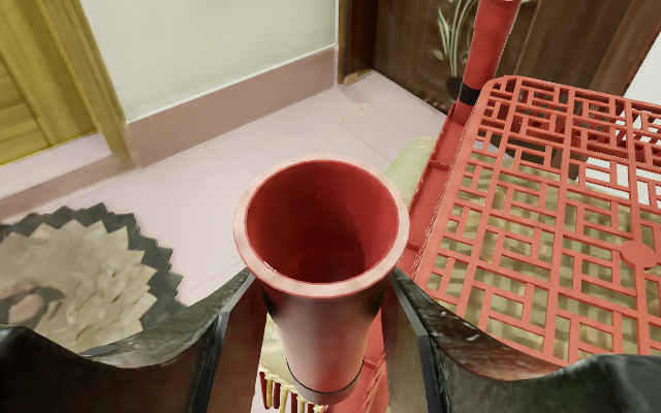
From the lens, the red lattice rack located at (444, 175) is about 49.2 cm away.
The image puts the red leg located at (298, 230) at a depth of 14.9 cm.
The estimated depth of the surface at (106, 252) from the camera is 106.8 cm.
Of the two, the surface at (53, 285) and the surface at (530, 176), the one nearest the camera is the surface at (530, 176).
The depth of the surface at (505, 83) is 48.1 cm.
Taking the surface at (405, 410) as the reference, the surface at (453, 173) is farther away by 27.8 cm.
The depth of the surface at (452, 299) is 29.2 cm.
